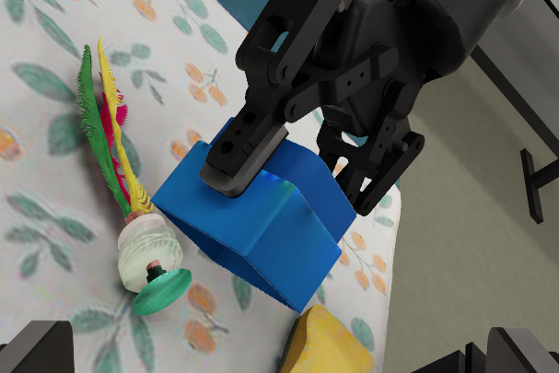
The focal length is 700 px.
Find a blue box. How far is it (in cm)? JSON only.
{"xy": [275, 216], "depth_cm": 28.3}
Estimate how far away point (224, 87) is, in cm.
63.3
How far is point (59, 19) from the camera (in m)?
0.512
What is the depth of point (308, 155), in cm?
29.4
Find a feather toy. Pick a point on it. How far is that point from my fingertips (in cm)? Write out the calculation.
Where the fingertips would meet: pixel (282, 355), depth ≈ 15.2 cm
Feather toy: pixel (137, 259), depth ≈ 41.3 cm
Forward = object depth − fingertip depth = 41.3 − 15.2 = 26.1 cm
Right of the fingertips ≈ -9.5 cm
Down from the fingertips ≈ 0.1 cm
Distance = √(forward² + right² + down²) = √(26.1² + (-9.5)² + 0.1²) = 27.8 cm
